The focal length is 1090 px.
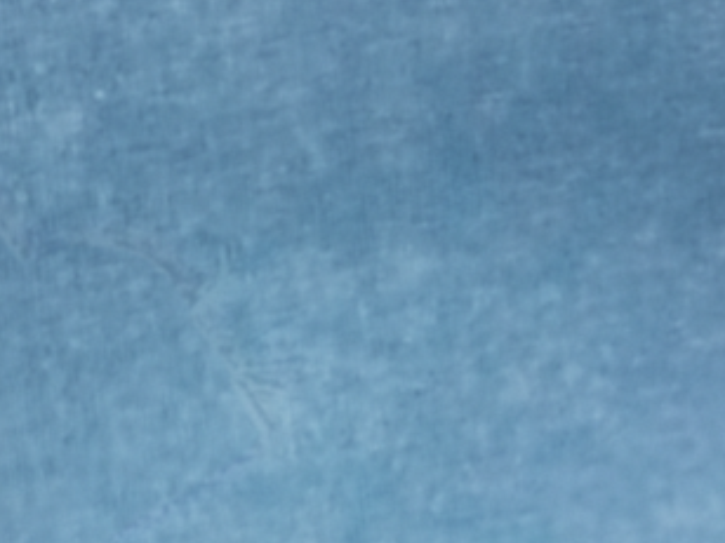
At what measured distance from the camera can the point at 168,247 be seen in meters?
0.457

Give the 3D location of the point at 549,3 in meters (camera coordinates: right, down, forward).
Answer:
(0.075, -0.107, 0.437)

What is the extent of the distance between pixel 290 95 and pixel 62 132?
0.095m

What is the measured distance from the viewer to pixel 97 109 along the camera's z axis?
452 mm

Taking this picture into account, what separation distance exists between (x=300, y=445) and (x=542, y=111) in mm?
172

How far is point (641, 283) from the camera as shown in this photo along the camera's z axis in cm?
44.9

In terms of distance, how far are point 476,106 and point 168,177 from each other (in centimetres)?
13.0

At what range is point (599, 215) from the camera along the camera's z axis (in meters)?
0.446

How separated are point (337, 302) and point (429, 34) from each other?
0.116 meters

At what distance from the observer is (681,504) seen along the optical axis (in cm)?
45.9

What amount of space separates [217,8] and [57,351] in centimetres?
15.8

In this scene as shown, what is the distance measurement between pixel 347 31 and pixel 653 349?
0.181 m

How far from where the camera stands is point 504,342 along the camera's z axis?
17.90 inches

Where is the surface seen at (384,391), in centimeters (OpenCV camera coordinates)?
(1.0, 5.0, 46.0)

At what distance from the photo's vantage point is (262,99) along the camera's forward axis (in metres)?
0.448

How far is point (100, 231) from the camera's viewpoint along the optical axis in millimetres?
458

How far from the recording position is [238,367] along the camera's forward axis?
0.462 meters

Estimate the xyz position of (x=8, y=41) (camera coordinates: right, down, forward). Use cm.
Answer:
(-14.3, -9.3, 45.0)
